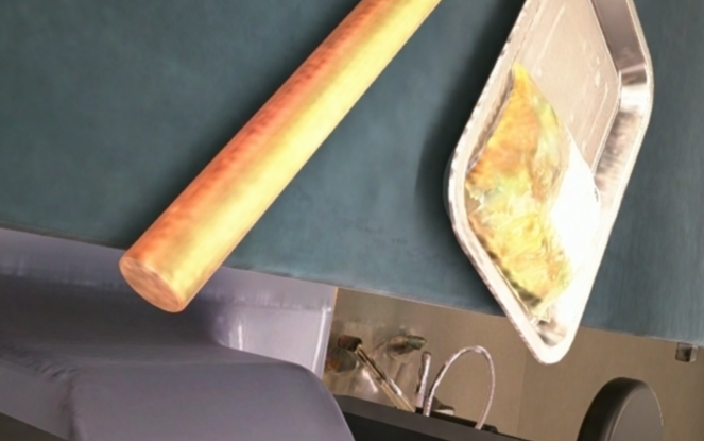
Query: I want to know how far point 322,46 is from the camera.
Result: 0.325 metres
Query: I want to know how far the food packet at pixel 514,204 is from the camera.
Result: 0.427 metres
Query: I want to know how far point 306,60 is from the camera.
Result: 0.323 metres
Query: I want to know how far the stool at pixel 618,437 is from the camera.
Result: 1.210 metres
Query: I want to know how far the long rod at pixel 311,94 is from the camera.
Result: 0.305 metres
